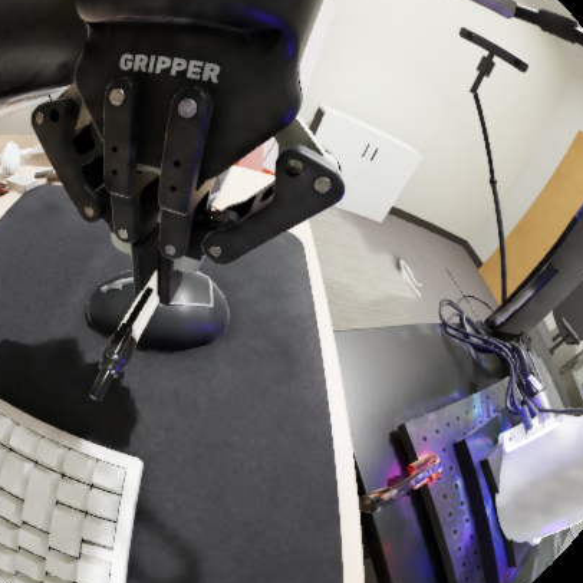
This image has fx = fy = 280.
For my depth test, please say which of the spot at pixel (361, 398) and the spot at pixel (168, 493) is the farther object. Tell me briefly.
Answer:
It would be the spot at pixel (361, 398).
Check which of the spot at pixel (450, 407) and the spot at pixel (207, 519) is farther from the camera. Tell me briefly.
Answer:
That would be the spot at pixel (450, 407).
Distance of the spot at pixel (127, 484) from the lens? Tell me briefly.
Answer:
Looks like 11.7 cm.
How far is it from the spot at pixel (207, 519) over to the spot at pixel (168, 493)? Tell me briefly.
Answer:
My estimate is 3.1 cm.
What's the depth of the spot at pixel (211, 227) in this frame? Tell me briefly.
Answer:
Looks like 10.3 cm.
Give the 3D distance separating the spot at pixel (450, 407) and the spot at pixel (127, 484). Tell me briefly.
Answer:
About 35.2 cm, straight-line.
